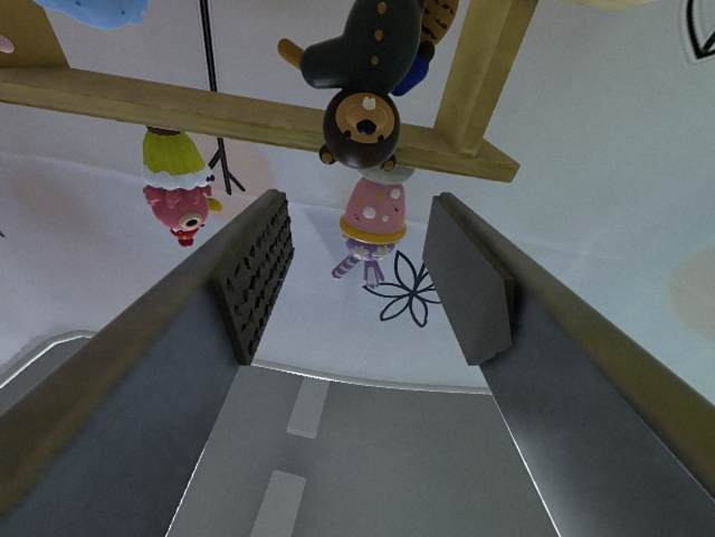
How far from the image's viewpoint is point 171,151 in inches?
5.49

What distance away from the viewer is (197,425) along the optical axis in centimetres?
4.1

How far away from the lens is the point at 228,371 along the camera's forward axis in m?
0.051

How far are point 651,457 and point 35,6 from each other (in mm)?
278

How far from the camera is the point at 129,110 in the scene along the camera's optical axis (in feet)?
0.370

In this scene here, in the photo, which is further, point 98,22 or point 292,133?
point 292,133

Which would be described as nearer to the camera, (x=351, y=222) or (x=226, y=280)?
(x=226, y=280)

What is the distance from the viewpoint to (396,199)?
0.153 m

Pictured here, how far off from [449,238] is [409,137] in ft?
0.289

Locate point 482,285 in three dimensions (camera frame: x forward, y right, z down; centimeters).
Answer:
(5.2, 2.5, 0.4)

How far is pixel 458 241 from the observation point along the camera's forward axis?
2.51 inches

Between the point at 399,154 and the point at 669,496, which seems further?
the point at 399,154

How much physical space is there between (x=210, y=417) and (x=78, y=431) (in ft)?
0.080

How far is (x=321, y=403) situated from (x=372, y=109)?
168.7 centimetres

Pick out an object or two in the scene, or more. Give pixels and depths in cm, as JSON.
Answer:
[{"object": "purple pink figurine", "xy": [383, 194], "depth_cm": 15.0}, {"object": "dark figurine", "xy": [394, 33], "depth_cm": 6.4}]

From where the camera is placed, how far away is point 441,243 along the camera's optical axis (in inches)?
2.99

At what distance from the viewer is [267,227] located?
0.066 metres

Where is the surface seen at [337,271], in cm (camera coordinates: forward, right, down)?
(19.5, -1.5, 0.2)
